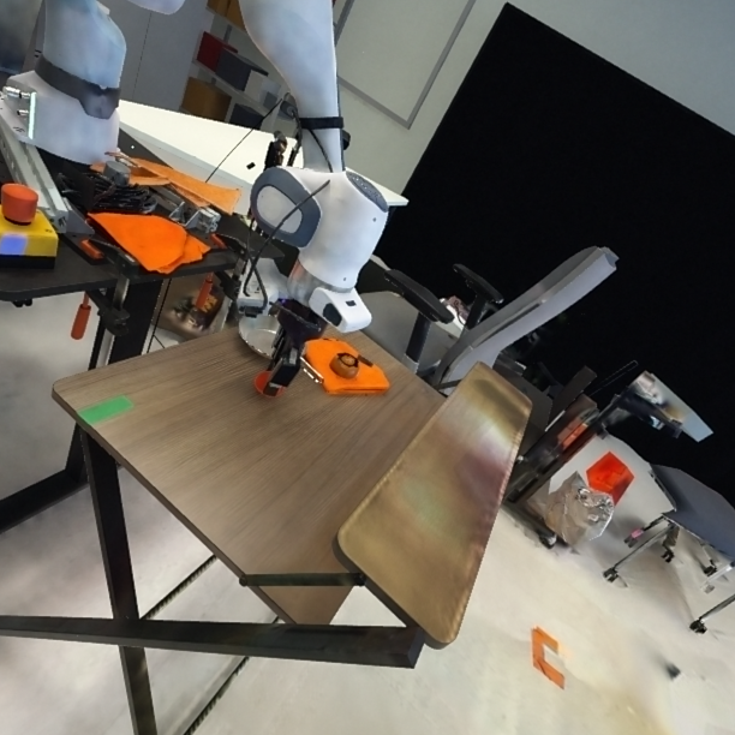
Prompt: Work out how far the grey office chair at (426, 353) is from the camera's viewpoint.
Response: roughly 1580 mm

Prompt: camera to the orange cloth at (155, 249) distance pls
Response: roughly 792 mm

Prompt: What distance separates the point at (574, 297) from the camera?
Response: roughly 1217 mm

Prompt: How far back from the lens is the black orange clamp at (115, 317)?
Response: roughly 733 mm

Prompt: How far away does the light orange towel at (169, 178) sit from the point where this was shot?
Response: roughly 924 mm

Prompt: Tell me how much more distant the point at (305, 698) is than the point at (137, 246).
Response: roughly 311 mm

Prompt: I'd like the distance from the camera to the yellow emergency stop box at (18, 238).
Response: roughly 608 mm

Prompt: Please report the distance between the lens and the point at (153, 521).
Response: roughly 1227 mm

